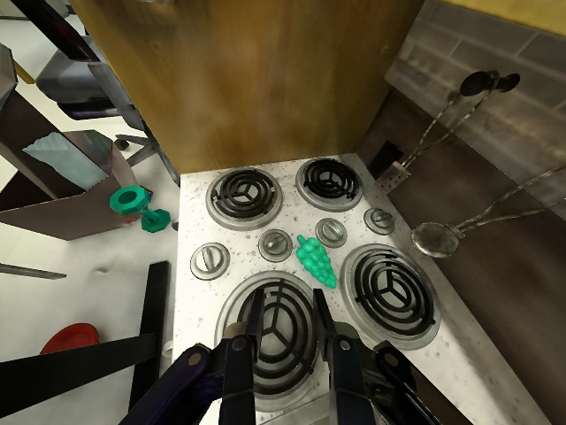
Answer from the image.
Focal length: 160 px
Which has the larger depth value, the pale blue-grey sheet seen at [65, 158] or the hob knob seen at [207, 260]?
The pale blue-grey sheet.
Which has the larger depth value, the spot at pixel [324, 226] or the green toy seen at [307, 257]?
The spot at pixel [324, 226].
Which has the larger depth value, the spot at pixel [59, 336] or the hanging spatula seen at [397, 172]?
The spot at pixel [59, 336].
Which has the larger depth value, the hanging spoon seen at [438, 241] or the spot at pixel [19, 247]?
The spot at pixel [19, 247].
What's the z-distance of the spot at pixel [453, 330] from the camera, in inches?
8 in.
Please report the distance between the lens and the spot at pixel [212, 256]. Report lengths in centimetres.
23 cm.
